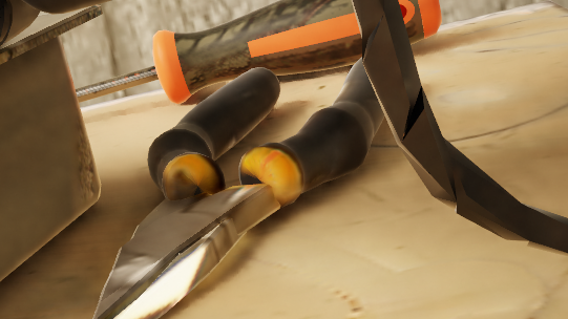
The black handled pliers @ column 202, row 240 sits 0.22 m from the camera.
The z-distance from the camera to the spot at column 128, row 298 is 0.21 m.
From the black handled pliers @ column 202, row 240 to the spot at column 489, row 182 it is 0.08 m.
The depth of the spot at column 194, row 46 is 0.37 m.
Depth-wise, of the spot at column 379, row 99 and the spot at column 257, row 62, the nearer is the spot at column 379, row 99.
